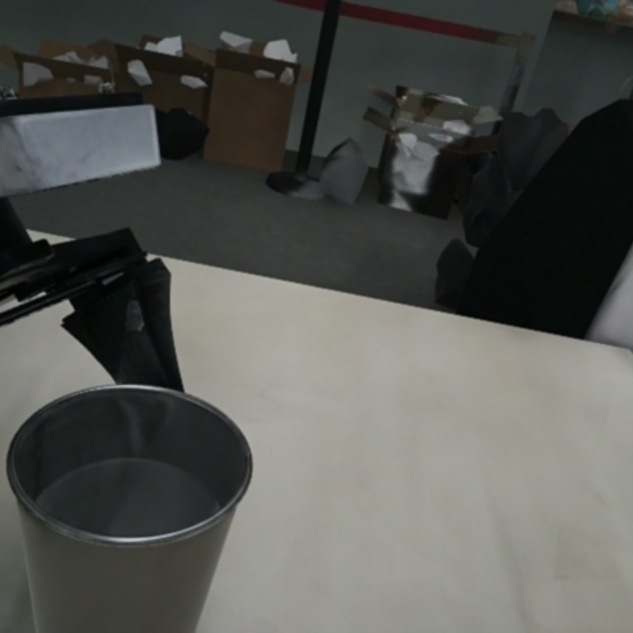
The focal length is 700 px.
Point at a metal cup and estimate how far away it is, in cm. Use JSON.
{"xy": [98, 495], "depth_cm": 28.7}
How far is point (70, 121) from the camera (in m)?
0.219
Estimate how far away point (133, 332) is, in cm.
30.7
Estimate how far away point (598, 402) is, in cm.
61.5
